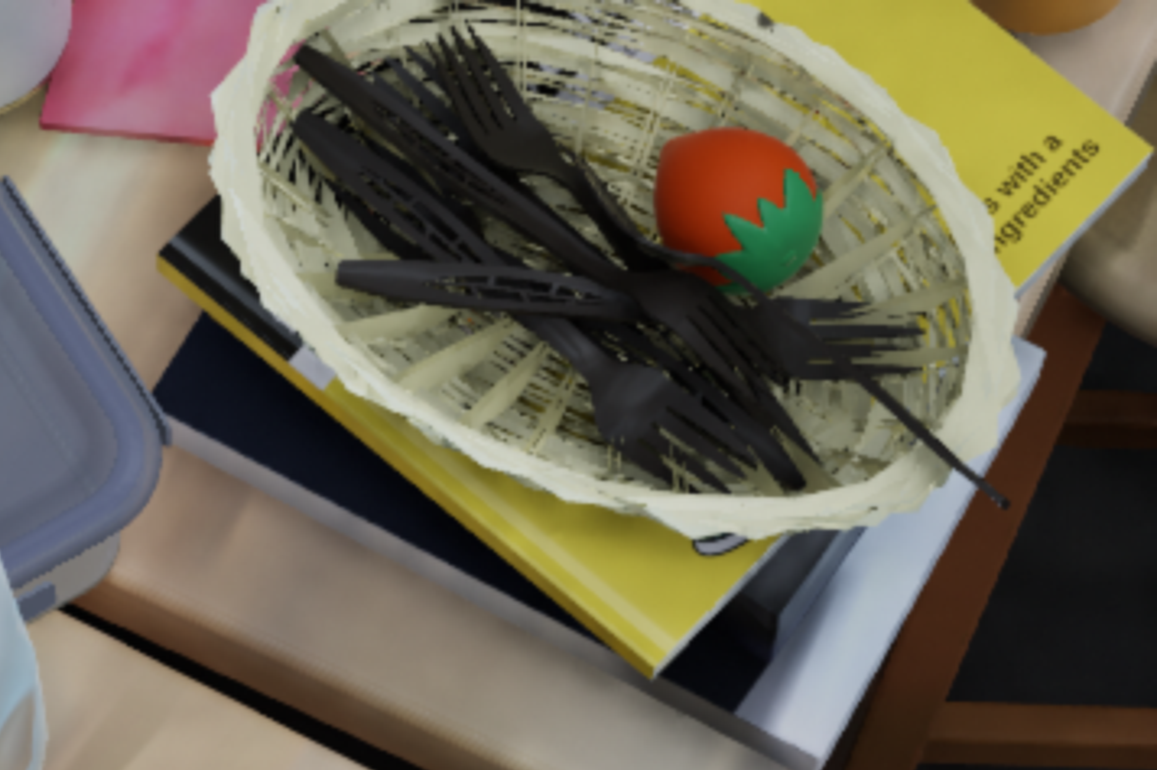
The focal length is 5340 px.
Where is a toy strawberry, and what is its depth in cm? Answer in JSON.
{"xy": [775, 212], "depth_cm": 148.2}
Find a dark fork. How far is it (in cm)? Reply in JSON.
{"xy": [658, 290], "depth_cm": 147.7}
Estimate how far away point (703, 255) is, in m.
1.49
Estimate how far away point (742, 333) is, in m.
1.48
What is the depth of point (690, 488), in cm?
147.0
